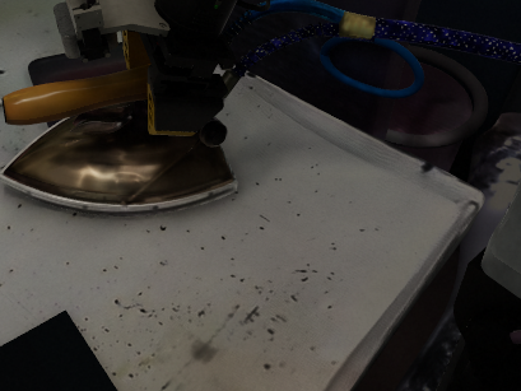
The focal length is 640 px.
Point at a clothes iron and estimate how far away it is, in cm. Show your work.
Position in the image: (108, 115)
Opposite edges: (4, 167), (225, 125)
Apparent span = sqrt((225 - 4)^2 + (167 - 125)^2) = 225 px
Actual span ≈ 20.4 cm
Depth = focal length * actual span / apparent span = 640 * 20.4 / 225 = 58.0 cm
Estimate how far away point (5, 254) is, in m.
0.55
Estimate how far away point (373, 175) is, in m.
0.62
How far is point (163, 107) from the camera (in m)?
0.49
